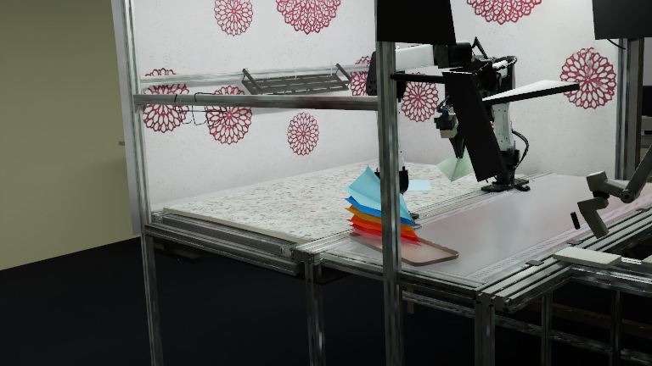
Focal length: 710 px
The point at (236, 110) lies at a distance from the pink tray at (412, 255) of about 4 feet.
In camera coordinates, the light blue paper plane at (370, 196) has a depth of 6 feet.
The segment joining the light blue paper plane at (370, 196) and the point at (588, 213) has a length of 2 feet.
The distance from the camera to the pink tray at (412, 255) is 5 feet.
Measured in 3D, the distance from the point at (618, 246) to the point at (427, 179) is 3 feet.
